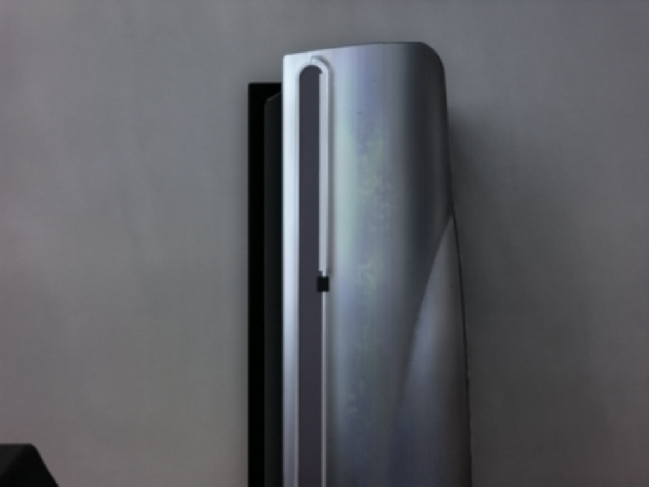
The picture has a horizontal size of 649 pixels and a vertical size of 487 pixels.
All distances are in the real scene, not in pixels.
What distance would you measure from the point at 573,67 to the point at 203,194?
0.13 m

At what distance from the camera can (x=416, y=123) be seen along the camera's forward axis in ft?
0.36

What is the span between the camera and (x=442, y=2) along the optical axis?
0.16 metres

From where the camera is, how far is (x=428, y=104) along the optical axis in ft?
0.36

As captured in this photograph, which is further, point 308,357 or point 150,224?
point 150,224

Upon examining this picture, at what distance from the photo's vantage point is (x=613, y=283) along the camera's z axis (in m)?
0.16

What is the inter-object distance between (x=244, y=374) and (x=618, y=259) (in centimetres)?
12.9

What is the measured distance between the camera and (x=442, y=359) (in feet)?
0.35

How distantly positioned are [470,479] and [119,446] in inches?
4.24

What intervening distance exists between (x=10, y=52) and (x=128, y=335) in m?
0.10

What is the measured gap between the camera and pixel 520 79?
0.16 m

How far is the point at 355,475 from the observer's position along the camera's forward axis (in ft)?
0.36

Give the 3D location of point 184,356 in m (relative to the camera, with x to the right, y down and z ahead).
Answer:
(-0.044, 0.036, 0.152)

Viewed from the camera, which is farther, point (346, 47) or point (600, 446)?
point (600, 446)

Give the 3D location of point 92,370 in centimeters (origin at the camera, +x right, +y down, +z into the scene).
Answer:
(-7.3, 4.0, 15.0)

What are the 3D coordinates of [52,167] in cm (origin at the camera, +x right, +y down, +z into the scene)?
(-8.6, -2.4, 15.1)

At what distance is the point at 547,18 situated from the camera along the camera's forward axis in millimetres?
159

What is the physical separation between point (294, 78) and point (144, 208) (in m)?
0.07

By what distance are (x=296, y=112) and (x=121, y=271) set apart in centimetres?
7.9

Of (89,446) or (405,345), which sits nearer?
(405,345)

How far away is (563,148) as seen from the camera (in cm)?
15.9
